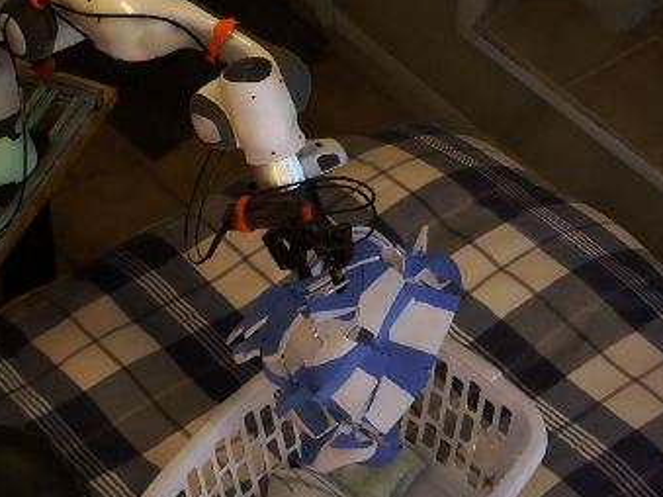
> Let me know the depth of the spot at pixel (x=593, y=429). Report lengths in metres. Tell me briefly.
That's 3.59 metres.
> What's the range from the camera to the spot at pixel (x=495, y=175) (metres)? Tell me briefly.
The spot at pixel (x=495, y=175) sits about 3.99 metres away.
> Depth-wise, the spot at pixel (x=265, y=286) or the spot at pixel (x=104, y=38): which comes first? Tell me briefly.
Should be the spot at pixel (x=104, y=38).
